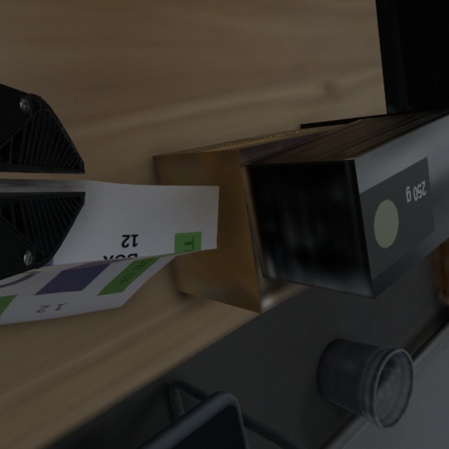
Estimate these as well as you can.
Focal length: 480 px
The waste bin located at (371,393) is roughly 24.9 centimetres across.
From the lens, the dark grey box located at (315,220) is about 25.3 centimetres away.
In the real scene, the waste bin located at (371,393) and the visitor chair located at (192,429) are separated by 83.2 centimetres, point to point.
